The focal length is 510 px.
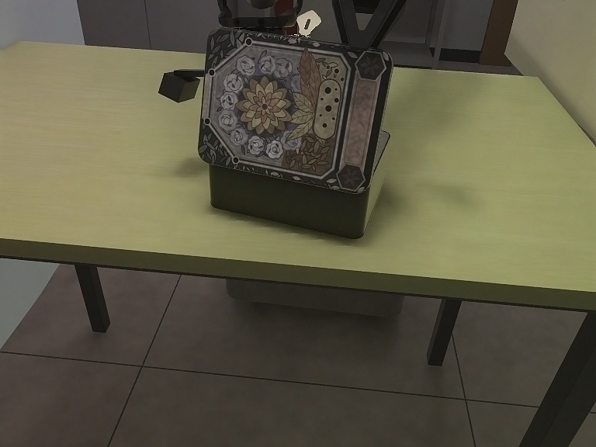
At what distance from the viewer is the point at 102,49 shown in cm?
96.8

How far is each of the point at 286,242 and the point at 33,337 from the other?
3.663 feet

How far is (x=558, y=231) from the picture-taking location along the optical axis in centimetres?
53.5

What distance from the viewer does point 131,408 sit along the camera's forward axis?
1.178m

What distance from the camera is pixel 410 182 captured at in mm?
605

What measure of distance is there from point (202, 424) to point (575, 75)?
39.81 inches

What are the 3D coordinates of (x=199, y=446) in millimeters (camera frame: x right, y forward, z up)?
(-213, 1109, -485)

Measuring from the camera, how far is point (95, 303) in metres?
1.296

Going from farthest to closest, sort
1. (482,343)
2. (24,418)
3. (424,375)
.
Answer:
(482,343) > (424,375) > (24,418)

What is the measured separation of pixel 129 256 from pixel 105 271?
3.816ft

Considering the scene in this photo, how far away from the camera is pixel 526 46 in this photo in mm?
1043

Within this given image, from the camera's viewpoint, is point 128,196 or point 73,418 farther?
point 73,418

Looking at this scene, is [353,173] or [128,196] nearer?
[353,173]

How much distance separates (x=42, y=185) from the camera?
568mm

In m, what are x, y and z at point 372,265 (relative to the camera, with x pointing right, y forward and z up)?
(0.070, 0.477, -0.040)

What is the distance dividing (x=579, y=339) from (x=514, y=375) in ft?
2.640

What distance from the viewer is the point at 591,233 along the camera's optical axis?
0.535 meters

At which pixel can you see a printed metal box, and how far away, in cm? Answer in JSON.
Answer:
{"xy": [294, 126], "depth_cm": 46.4}
